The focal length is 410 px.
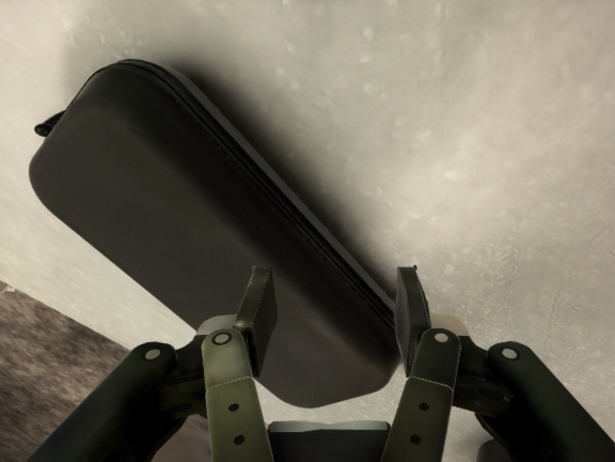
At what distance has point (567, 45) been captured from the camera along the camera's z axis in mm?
163

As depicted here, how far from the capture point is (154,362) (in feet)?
0.390

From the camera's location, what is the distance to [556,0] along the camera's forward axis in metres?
0.156

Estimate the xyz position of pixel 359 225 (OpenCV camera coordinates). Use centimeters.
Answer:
(3.2, -0.4, 24.8)

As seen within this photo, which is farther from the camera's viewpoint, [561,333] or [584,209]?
[561,333]

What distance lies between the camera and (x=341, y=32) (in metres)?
0.187

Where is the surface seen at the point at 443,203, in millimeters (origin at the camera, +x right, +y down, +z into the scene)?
(76, -15, 223)

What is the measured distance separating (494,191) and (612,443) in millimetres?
145

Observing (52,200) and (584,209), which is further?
(52,200)

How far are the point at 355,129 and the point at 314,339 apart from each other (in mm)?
117

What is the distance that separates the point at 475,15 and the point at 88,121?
0.171 metres

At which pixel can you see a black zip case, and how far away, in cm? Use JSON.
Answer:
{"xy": [180, 193], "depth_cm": 19.5}

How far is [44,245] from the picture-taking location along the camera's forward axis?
34.5 cm

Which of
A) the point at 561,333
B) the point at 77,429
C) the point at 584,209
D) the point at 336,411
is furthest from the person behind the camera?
the point at 336,411

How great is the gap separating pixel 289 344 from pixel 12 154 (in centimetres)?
22.6

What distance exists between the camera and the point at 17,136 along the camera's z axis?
0.926 feet

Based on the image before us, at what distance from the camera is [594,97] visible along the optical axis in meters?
0.171

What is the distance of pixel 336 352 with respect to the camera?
23.3cm
